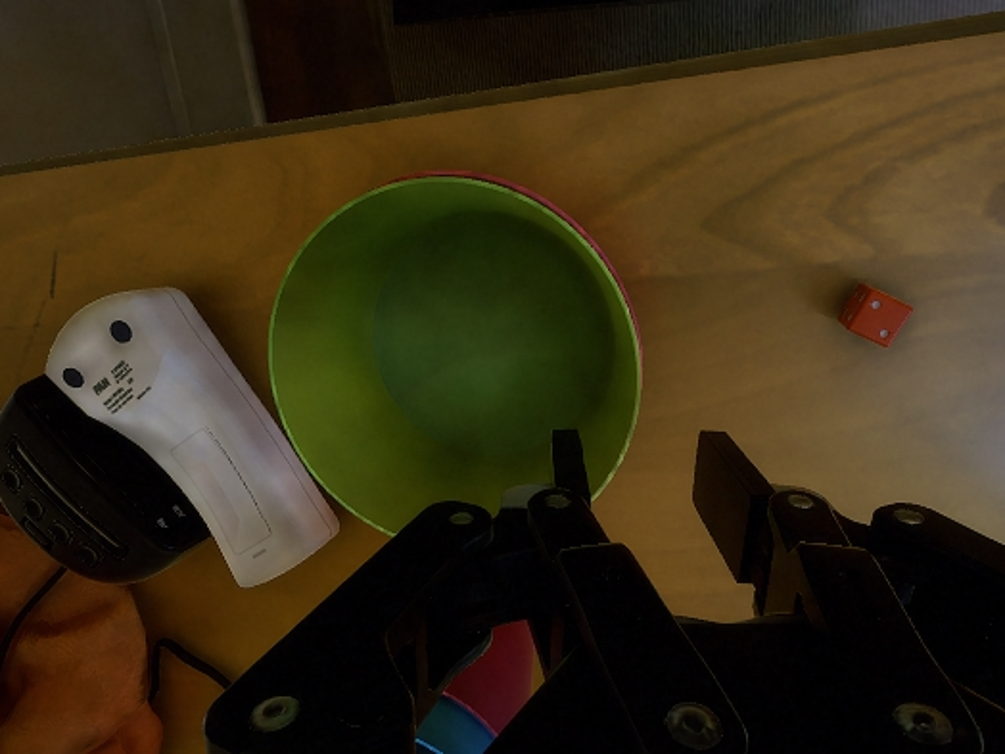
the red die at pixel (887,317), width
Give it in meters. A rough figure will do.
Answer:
0.02 m.
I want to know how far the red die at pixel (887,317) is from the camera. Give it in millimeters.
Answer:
207 mm.
